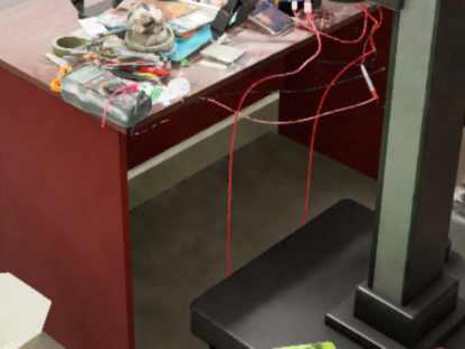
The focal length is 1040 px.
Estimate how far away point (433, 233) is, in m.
2.09
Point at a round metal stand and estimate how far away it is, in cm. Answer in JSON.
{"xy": [138, 43], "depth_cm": 221.8}
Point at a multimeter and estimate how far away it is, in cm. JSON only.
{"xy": [82, 81], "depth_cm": 204.3}
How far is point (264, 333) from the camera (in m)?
2.21
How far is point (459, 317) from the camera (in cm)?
220.4
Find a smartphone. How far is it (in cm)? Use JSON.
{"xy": [259, 16], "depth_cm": 236.1}
